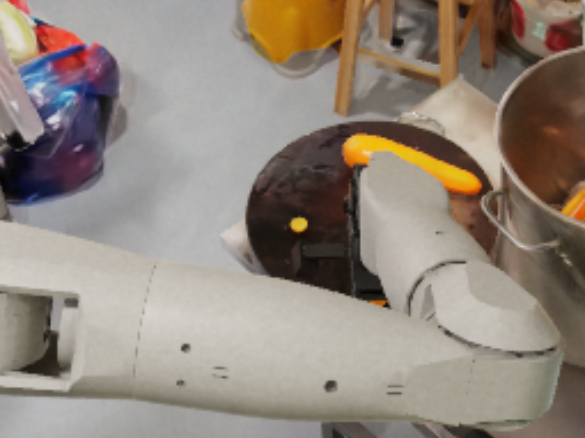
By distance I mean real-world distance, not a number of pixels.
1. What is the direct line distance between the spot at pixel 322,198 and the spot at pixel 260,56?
Estimated: 53.4 in.
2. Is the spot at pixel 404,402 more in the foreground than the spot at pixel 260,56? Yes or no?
yes
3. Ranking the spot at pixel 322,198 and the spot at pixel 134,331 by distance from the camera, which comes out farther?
The spot at pixel 322,198, I'd say.
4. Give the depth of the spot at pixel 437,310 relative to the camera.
Its depth is about 42.8 in.
